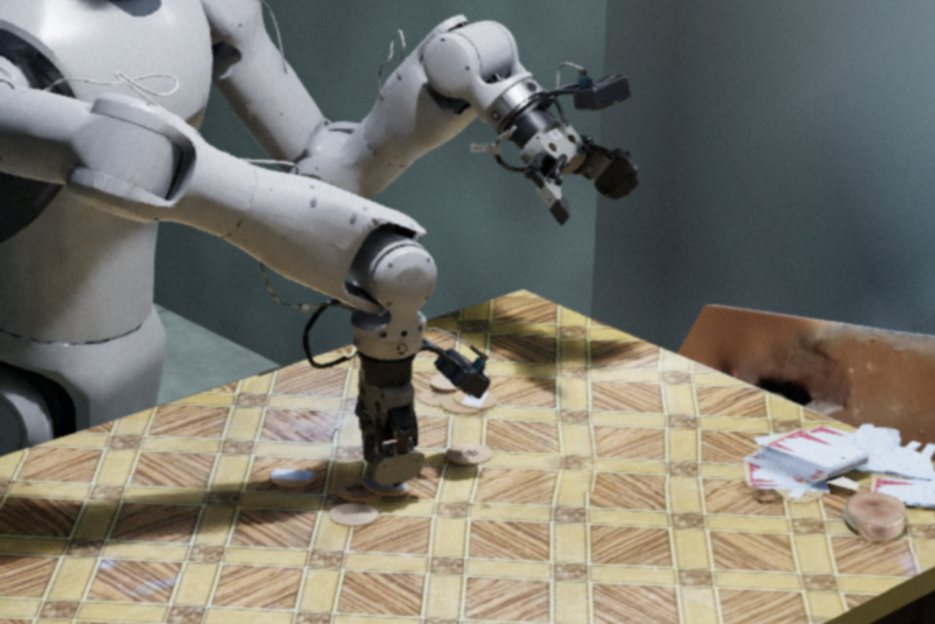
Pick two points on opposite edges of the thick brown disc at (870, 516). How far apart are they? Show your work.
True size ≈ 6.8 cm
Edge pixels: (843, 516), (905, 516)
Size in pixels = 905 - 843 = 62 px
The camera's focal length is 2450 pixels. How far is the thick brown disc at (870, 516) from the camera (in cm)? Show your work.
Distance from the camera = focal length * true size / size in pixels = 2450 * 6.8 / 62 = 268.7 cm
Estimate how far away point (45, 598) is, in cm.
248.9
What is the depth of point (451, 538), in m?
2.634
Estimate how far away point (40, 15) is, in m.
2.712
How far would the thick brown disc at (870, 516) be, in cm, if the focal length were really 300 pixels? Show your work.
Distance from the camera = focal length * true size / size in pixels = 300 * 6.8 / 62 = 32.9 cm
